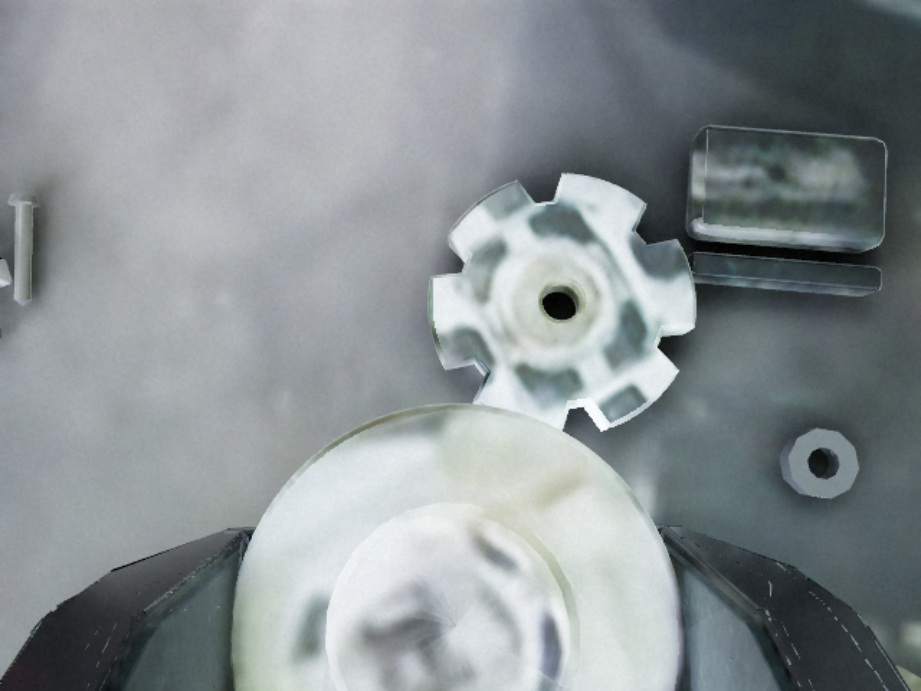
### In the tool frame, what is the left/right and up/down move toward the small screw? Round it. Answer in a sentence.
The horizontal and vertical correction to target the small screw is 0.07 m left and 0.02 m up.

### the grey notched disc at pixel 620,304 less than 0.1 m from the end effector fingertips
Yes.

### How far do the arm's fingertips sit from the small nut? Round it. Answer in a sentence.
The gap from the gripper tips to the small nut is around 0.07 m.

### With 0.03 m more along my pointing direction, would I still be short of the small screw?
Yes.

